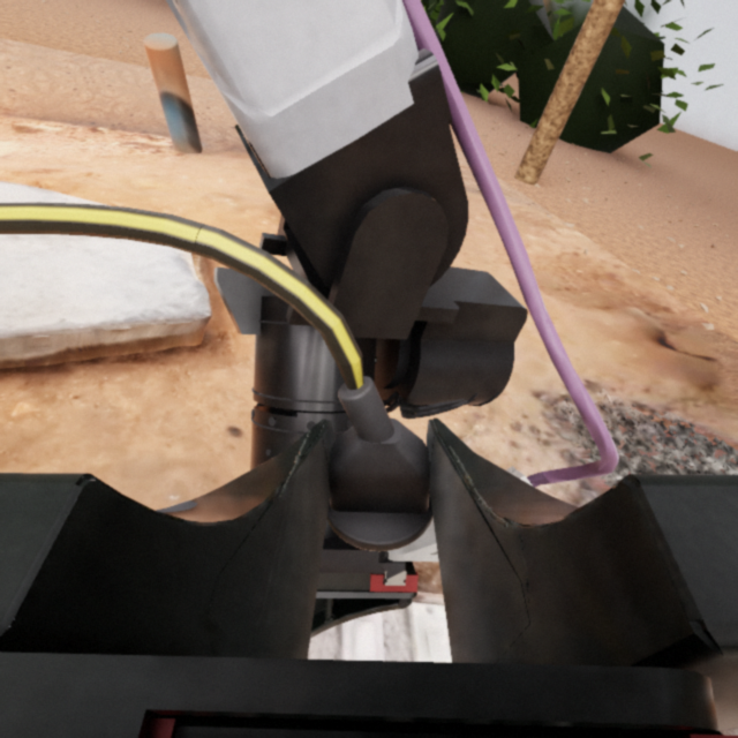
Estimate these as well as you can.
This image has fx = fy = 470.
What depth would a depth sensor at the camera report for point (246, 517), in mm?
68 mm
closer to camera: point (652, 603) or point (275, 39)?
Point (652, 603)
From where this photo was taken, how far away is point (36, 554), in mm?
30 mm
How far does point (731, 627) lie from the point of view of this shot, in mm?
25 mm
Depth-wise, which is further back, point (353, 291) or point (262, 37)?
Point (353, 291)
